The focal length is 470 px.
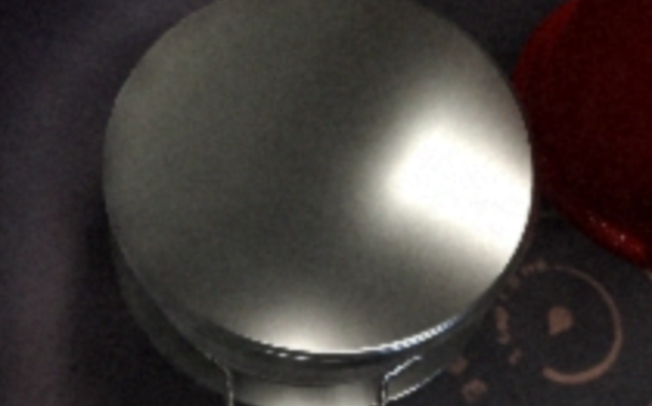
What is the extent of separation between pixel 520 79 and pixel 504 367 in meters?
0.077

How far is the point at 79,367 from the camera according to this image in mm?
94

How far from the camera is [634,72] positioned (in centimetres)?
11.1

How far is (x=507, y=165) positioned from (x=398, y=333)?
0.130 feet

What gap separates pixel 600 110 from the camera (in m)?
0.119

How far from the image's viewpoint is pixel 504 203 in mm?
94

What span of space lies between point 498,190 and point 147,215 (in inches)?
2.55

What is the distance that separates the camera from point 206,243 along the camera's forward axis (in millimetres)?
82

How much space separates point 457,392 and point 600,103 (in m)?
0.069

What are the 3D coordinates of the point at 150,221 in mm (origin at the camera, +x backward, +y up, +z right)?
(-82, -5, -33)

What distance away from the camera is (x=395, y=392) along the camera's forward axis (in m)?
0.100

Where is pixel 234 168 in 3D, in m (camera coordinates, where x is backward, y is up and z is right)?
(-0.090, 0.004, -0.018)

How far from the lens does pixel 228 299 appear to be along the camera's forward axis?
77 mm

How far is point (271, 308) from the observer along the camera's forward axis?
0.254ft

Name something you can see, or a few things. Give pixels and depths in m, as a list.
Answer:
- metal pot [259,178]: 0.090 m
